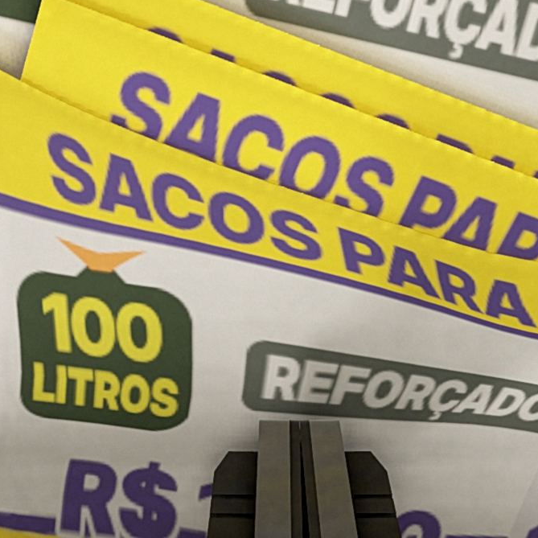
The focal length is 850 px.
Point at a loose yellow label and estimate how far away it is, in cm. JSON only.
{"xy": [418, 168], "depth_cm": 13.8}
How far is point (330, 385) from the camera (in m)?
0.154
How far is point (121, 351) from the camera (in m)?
0.151
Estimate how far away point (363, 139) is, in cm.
13.6
